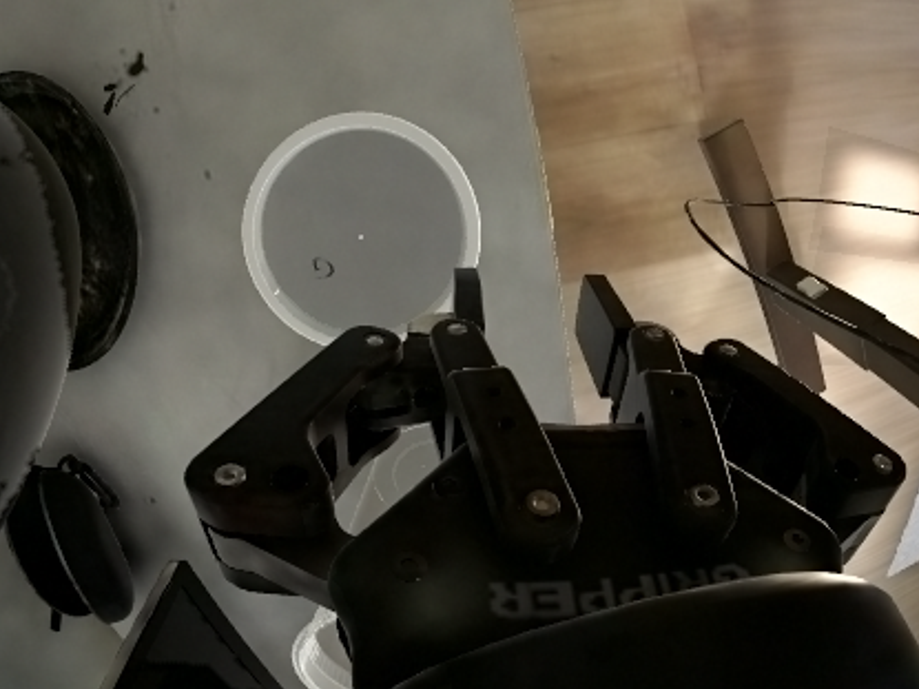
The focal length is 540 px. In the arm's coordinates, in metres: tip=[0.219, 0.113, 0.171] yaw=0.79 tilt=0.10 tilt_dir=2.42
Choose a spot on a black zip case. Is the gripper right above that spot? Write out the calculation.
Black zip case: at (74, 521)
Where the gripper would land: (501, 228)
Offset right in the image ≈ -0.263 m
Offset up in the image ≈ -0.190 m
Image right, in the arm's axes = (cos(yaw), sin(yaw)) = (cos(0.79), sin(0.79)) = (0.704, 0.710)
Image up, in the arm's axes = (-sin(yaw), cos(yaw)) = (-0.710, 0.704)
Move = offset right * image right + offset up * image up = -0.263 * (0.704, 0.710) + (-0.190) * (-0.710, 0.704) = (-0.050, -0.320) m
New position = tip + move = (0.219, 0.113) + (-0.050, -0.320) = (0.169, -0.207) m
Length of the move = sqrt((-0.050)^2 + (-0.320)^2) = 0.324 m
Lined up (within 0.02 m)? 0.324 >= 0.02, so no
